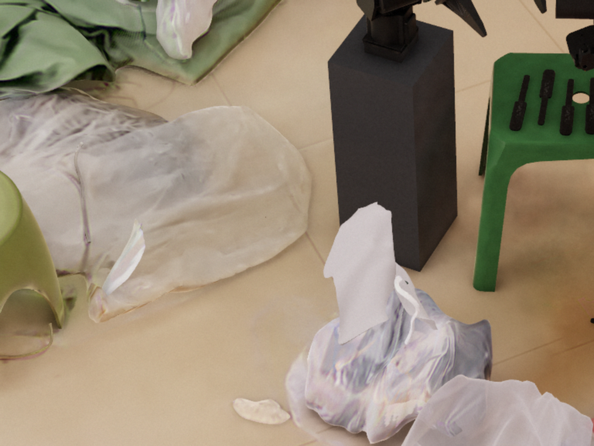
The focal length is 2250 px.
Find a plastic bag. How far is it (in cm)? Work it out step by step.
Position in the image: (415, 341)
Endpoints: (305, 401), (426, 292)
Size in pixels = √((426 − 305)² + (401 − 292)²) = 163 px
Real size ≈ 24.6 cm
Depth = focal length × real size / size in pixels = 2250 × 24.6 / 163 = 339.6 cm
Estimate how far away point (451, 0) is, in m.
2.911
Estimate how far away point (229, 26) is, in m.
3.961
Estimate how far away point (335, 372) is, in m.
3.301
